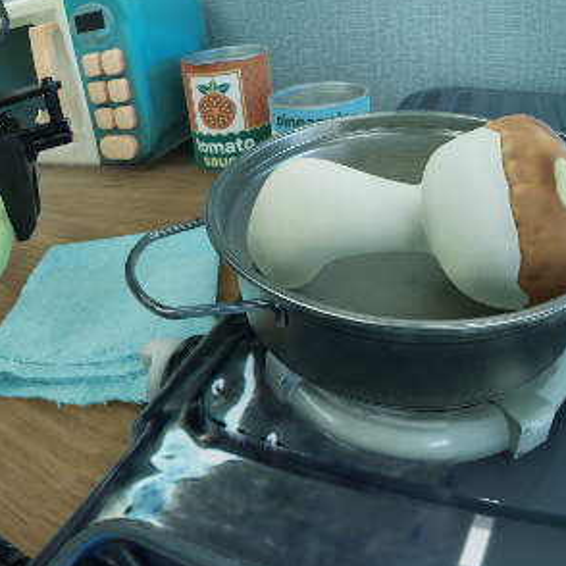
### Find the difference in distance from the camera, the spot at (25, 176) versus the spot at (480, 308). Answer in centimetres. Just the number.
7.9

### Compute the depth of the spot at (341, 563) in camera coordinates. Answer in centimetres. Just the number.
8.7

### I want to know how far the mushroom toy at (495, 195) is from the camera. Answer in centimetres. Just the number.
8.4

